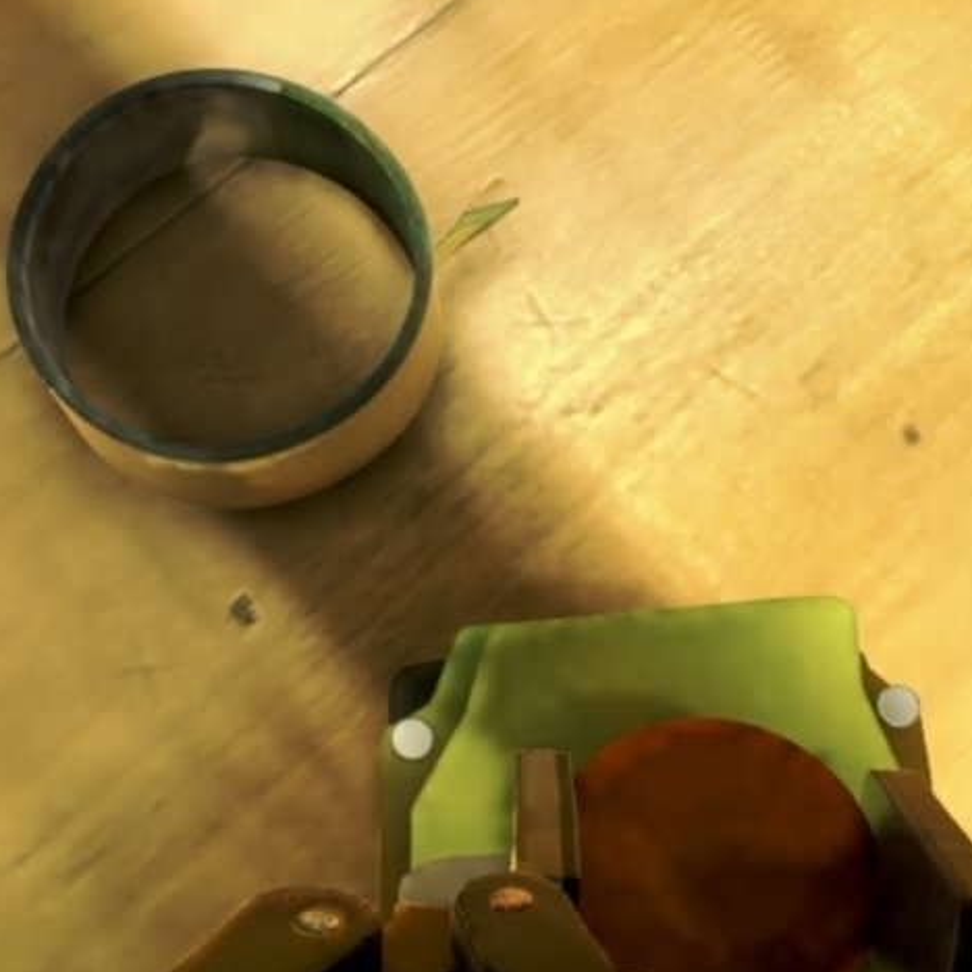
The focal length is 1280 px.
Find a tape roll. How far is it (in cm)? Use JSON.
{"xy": [192, 111], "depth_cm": 25.9}
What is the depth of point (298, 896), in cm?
12.3
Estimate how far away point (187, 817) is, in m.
0.254
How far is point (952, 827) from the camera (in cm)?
15.0
